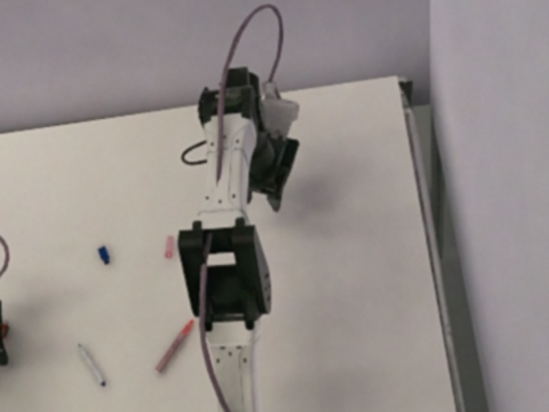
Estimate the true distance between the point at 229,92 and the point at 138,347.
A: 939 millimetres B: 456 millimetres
B
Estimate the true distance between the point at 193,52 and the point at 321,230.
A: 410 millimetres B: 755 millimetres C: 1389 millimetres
A
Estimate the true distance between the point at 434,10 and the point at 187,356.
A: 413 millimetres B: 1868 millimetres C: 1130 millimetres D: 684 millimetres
D
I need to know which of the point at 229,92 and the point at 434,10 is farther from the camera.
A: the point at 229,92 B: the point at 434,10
B
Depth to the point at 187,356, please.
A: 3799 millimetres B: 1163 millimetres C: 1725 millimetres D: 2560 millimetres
B
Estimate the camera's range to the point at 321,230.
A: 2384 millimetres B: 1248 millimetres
B
